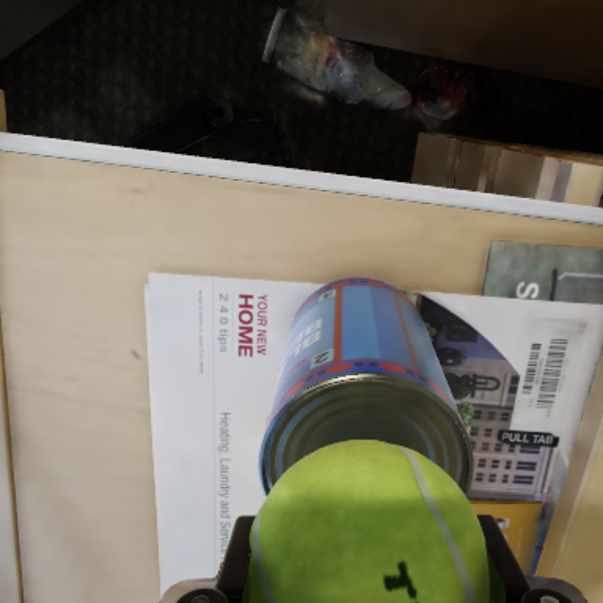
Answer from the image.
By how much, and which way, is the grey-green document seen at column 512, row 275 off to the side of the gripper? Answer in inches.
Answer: The side-to-side move that centers the gripper on the grey-green document seen at column 512, row 275 is 3.2in right.
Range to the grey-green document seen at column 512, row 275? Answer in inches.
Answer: From the viewpoint of this photo, the grey-green document seen at column 512, row 275 is 11.1in away.
